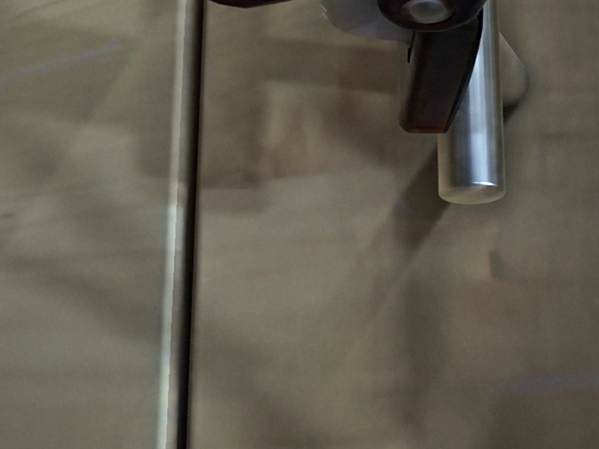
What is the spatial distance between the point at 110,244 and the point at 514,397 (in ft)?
0.337

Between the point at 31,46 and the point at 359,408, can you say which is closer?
the point at 359,408

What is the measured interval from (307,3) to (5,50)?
88mm

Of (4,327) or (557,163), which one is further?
(4,327)

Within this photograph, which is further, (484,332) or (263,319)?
(263,319)

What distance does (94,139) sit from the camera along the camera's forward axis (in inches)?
10.51

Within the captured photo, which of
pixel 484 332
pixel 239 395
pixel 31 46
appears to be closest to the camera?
pixel 484 332

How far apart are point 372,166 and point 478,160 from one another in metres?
0.047

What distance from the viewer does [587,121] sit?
0.700ft

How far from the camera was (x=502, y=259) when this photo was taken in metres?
0.214

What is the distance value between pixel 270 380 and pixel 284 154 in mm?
50

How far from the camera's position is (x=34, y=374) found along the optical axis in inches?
10.11

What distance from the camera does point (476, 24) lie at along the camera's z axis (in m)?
0.129

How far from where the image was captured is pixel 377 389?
0.720ft

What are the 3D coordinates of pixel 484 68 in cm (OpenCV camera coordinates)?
(3.3, -2.8, 19.4)

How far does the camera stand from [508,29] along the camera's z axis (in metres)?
0.226

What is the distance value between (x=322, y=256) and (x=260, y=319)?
19mm

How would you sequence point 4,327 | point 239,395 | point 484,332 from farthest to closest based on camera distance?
point 4,327
point 239,395
point 484,332

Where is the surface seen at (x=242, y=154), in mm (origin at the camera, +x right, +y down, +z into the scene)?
(-13, -16, 249)

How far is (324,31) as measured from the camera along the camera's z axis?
0.811ft

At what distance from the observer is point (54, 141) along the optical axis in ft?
0.894

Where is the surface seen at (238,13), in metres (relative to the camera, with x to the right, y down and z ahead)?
(-0.015, -0.050, 0.260)
